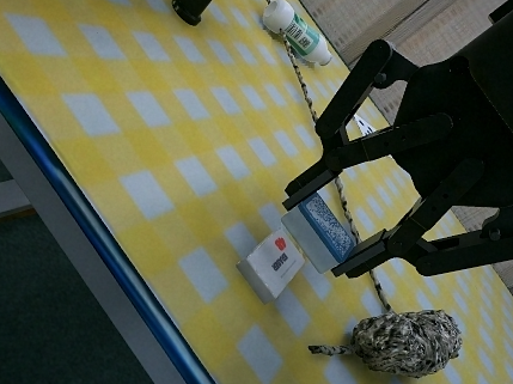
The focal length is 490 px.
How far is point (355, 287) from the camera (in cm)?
41.1
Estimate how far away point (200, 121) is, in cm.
36.7
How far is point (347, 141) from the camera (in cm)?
27.9
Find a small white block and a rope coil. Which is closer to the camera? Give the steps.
Small white block: pixel (263, 266), depth ≈ 30.1 cm
Rope coil: pixel (433, 341), depth ≈ 35.2 cm
Comparison: 30.1 < 35.2
Closer: small white block
